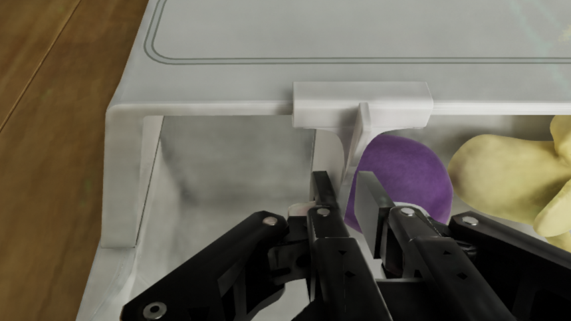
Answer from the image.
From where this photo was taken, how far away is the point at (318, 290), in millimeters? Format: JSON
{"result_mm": 105}
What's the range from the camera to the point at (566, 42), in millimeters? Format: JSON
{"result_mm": 138}
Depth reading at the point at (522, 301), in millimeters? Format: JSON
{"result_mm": 111}
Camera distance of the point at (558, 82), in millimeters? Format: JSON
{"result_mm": 123}
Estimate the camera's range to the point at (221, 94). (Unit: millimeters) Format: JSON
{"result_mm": 114}
